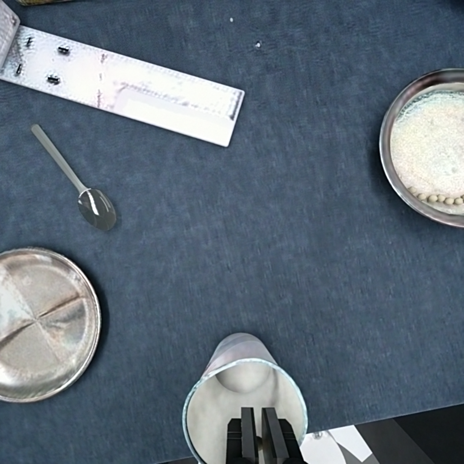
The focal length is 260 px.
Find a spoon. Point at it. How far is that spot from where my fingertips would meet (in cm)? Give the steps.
Where the fingertips would meet: pixel (258, 434), depth ≈ 13.5 cm
Spoon: pixel (105, 215), depth ≈ 25.5 cm
Forward = object depth − fingertip depth = 25.5 − 13.5 = 12.0 cm
Right of the fingertips ≈ -13.7 cm
Down from the fingertips ≈ -12.0 cm
Total distance = √(forward² + right² + down²) = √(12.0² + (-13.7)² + (-12.0)²) = 21.8 cm
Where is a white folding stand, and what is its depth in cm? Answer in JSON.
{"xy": [142, 103], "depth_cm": 25.9}
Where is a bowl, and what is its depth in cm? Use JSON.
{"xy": [442, 80], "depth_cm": 22.4}
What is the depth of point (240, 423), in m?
0.13
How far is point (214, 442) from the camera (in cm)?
18.0
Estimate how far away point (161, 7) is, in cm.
27.0
